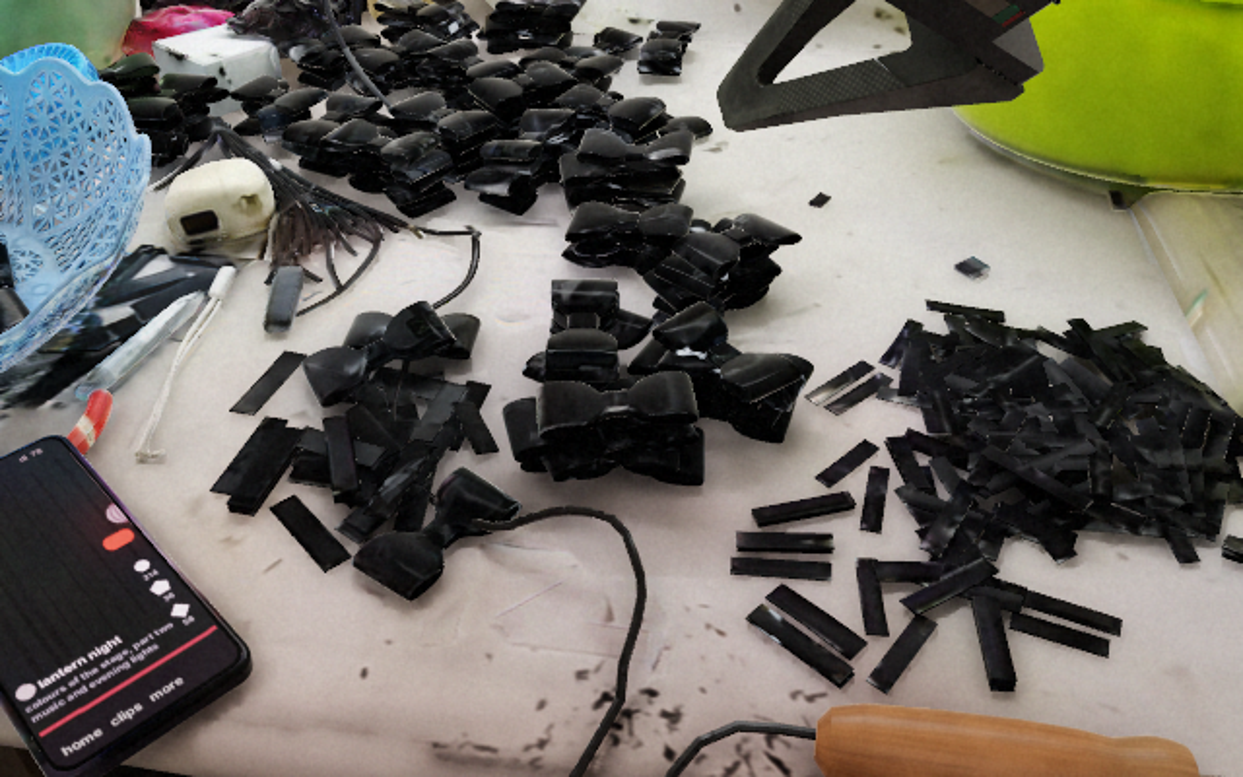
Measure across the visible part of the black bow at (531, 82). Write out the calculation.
Physical size: about 6.3 cm
Opposite edges: (478, 98), (567, 72)
Apparent size = sqrt((567 - 478)^2 + (98 - 72)^2) = 93 px
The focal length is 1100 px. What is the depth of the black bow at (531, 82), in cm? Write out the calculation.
Depth = focal length * physical size / apparent size = 1100 * 6.3 / 93 = 74.5 cm
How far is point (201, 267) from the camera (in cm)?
59.2
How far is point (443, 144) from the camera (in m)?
0.658
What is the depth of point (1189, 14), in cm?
55.3
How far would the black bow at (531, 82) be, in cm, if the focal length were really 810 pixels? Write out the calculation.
Depth = focal length * physical size / apparent size = 810 * 6.3 / 93 = 54.9 cm
